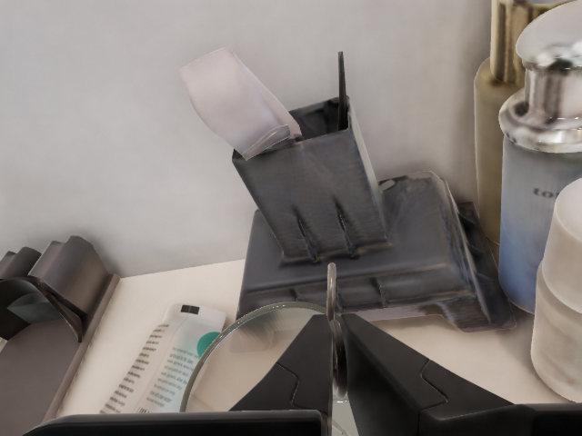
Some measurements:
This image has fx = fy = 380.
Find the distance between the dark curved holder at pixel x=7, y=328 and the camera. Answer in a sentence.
Seen from the camera, the dark curved holder at pixel x=7, y=328 lies at a depth of 35.3 cm.
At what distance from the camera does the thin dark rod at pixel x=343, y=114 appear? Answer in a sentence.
The camera sees the thin dark rod at pixel x=343, y=114 at a depth of 18.6 cm.
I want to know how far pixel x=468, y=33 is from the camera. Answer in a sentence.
From the lens, pixel x=468, y=33 is about 19.8 cm away.
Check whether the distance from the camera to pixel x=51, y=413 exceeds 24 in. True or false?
false
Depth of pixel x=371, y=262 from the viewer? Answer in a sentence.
The depth of pixel x=371, y=262 is 21.4 cm.
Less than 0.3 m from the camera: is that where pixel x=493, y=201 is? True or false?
true
